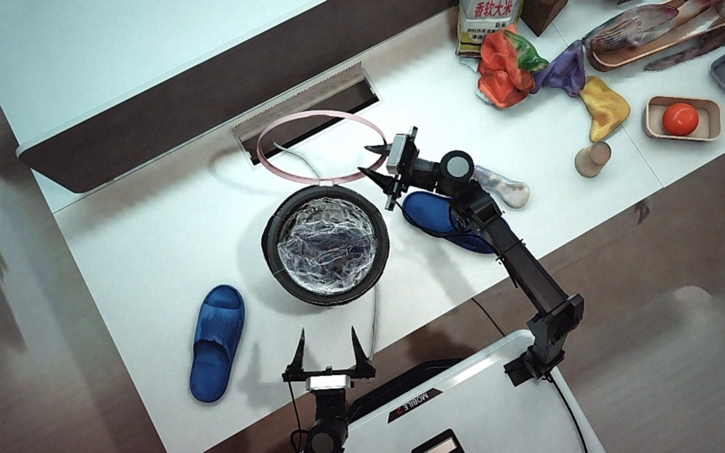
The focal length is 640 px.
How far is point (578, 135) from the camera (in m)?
1.644
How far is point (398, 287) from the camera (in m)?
1.562
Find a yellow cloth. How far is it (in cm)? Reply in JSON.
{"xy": [602, 102], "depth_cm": 163.2}
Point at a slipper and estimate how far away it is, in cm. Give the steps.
Location: (227, 306)
Endpoints: (204, 402), (228, 284)
Span in the image = √((228 - 204)² + (402 - 284)²) = 120 px
True span ≈ 27.8 cm
Distance from the camera = focal length · true span / span in the image = 640 · 27.8 / 120 = 148.3 cm
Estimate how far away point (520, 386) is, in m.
1.515
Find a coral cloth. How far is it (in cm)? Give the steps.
Location: (504, 73)
Endpoints: (488, 34), (513, 105)
Span in the image = √((513 - 488)² + (105 - 34)²) = 75 px
True span ≈ 18.6 cm
Distance from the camera = focal length · true span / span in the image = 640 · 18.6 / 75 = 158.7 cm
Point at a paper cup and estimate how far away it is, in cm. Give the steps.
Location: (593, 158)
Endpoints: (578, 173), (607, 143)
Span in the image = √((607 - 578)² + (173 - 143)²) = 42 px
True span ≈ 10.6 cm
Distance from the camera = focal length · true span / span in the image = 640 · 10.6 / 42 = 161.5 cm
